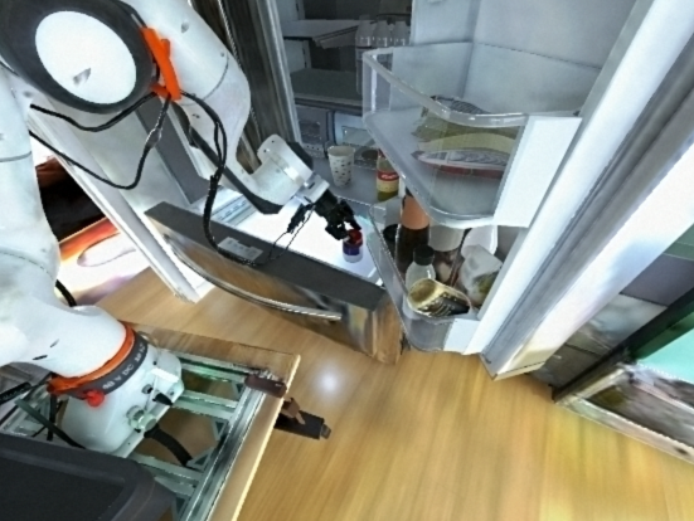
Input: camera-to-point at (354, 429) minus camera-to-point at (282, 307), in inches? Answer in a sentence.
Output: The front-to-back separation from the point at (282, 307) back to the point at (354, 429) is 17.5 in.
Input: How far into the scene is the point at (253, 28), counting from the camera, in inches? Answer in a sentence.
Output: In this image, the depth of the point at (253, 28) is roughly 25.9 in.
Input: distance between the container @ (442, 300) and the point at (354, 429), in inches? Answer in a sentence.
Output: The distance from the container @ (442, 300) to the point at (354, 429) is 41.7 in.
